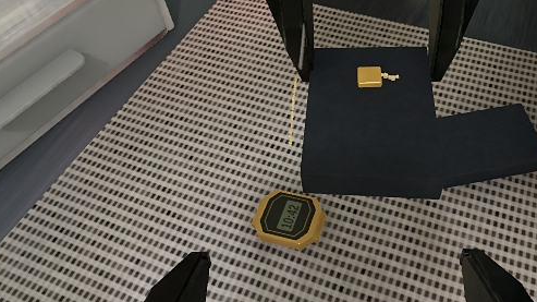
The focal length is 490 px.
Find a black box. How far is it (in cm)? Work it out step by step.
Location: (382, 120)
Edge pixels: (304, 122), (436, 122)
Span in pixels = 436 - 304 = 132 px
Physical span ≈ 4.6 cm
Distance = focal length * physical span / span in pixels = 490 * 4.6 / 132 = 17.1 cm
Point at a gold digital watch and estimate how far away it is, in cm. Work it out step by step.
Location: (278, 207)
Edge pixels: (256, 211), (323, 227)
Span in pixels = sqrt((323 - 256)^2 + (227 - 211)^2) = 69 px
Physical span ≈ 4.0 cm
Distance = focal length * physical span / span in pixels = 490 * 4.0 / 69 = 28.4 cm
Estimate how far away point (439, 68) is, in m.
0.18
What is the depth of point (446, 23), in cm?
16.5
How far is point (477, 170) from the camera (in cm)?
28.4
